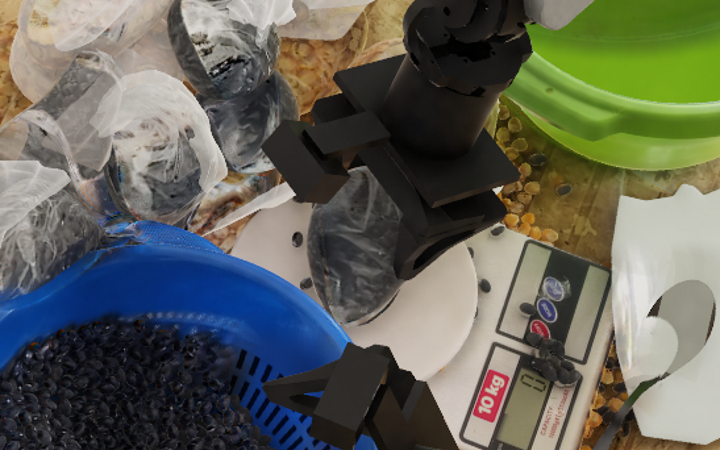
Between pixel x=30, y=434 and the sheet at x=652, y=262, the distance is 0.4 m.
From where the picture was taken, pixel x=437, y=269 is about 1.7 m away.
Measured from the camera, the sheet at x=652, y=262 is 1.7 m away.
Pixel x=437, y=269 lies at a distance from pixel x=496, y=207 of about 0.1 m.
Seen from the camera, pixel x=403, y=300 lies at a depth of 1.7 m.
The distance between the camera and pixel x=4, y=253 comes out to 1.6 m.
